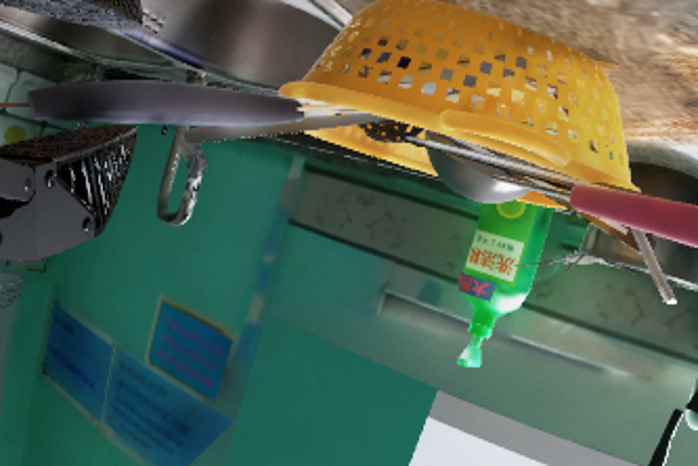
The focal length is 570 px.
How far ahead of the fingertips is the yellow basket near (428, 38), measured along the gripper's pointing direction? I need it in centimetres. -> 10.7 centimetres
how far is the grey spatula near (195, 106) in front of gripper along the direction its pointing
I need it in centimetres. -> 2.7 centimetres
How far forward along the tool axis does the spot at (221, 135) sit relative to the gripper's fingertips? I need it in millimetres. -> 134 millimetres
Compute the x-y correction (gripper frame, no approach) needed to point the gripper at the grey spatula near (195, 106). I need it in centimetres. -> Right: 1.7 centimetres and down: 1.1 centimetres
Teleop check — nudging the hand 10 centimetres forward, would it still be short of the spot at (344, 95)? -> No
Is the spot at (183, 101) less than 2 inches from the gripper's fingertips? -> Yes
